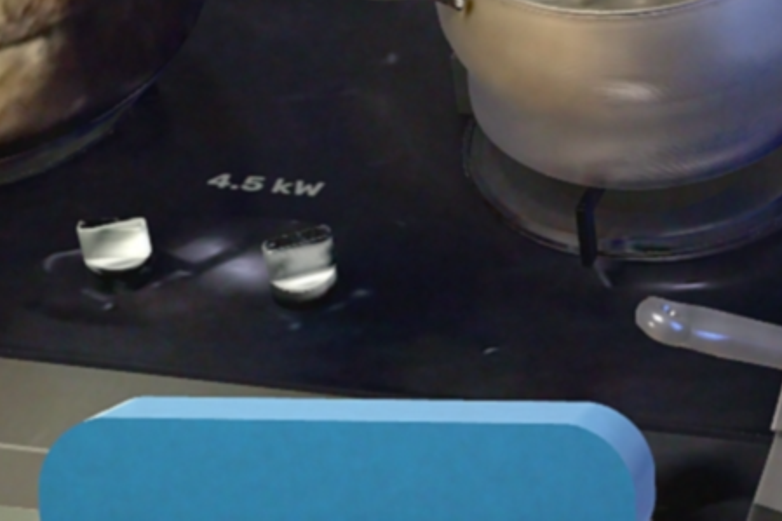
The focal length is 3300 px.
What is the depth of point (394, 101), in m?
1.892
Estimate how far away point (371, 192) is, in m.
1.826
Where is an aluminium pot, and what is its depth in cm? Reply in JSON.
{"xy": [660, 60], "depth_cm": 166.6}
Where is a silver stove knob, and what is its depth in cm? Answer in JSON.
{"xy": [309, 279], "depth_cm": 174.9}
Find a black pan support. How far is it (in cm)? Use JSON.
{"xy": [594, 196], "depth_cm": 173.8}
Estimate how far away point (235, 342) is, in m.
1.737
